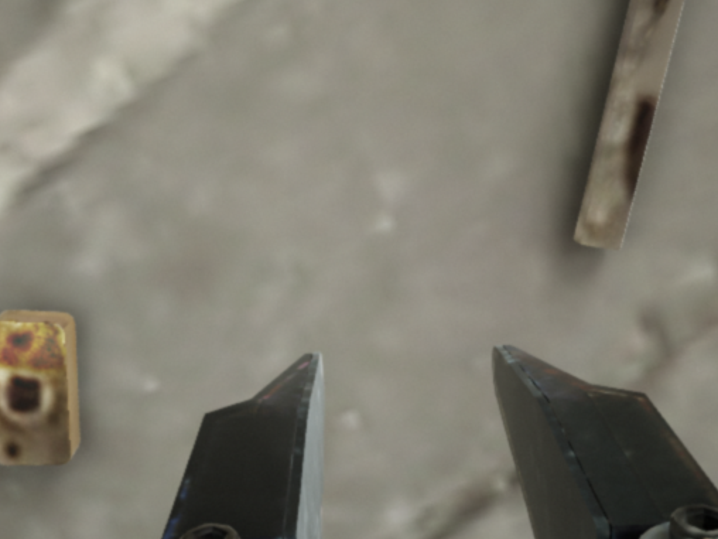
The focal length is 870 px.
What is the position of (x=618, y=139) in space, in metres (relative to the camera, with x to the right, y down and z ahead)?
(0.058, -0.029, 0.199)

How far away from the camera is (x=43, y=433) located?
0.714 ft

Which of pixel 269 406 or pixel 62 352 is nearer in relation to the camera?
pixel 269 406

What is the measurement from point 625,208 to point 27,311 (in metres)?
0.15

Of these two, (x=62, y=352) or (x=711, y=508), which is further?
(x=62, y=352)

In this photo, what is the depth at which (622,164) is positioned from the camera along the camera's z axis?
20.1 centimetres

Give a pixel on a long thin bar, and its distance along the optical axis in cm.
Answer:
(632, 72), 19.5 cm

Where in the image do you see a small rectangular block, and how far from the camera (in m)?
[48, 399], 0.215 m

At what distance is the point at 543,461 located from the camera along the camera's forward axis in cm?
10.1

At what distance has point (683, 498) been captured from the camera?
8.1 cm

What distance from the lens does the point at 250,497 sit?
0.09 m

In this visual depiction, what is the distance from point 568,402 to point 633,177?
11.4 cm

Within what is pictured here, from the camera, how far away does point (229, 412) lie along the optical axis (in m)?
0.10

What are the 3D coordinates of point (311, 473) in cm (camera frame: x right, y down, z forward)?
(-0.6, 2.4, 10.1)

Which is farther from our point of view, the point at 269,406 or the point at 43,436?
the point at 43,436

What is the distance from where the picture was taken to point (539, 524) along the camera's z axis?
0.348ft

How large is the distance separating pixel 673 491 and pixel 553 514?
1.8cm

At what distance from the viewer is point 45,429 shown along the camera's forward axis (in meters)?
0.22

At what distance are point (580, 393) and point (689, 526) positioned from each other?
3.4cm
